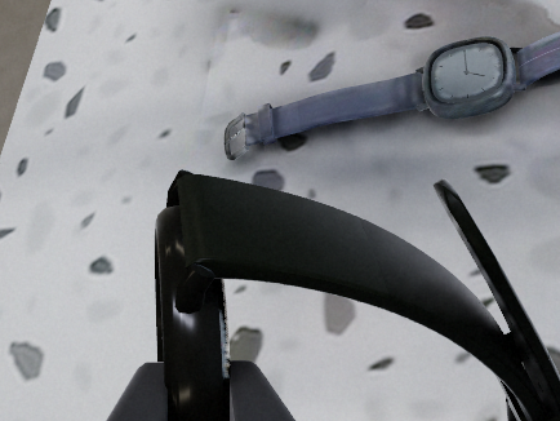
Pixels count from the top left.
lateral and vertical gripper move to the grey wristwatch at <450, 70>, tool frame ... 10 cm right / 7 cm down
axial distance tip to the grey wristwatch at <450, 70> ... 25 cm
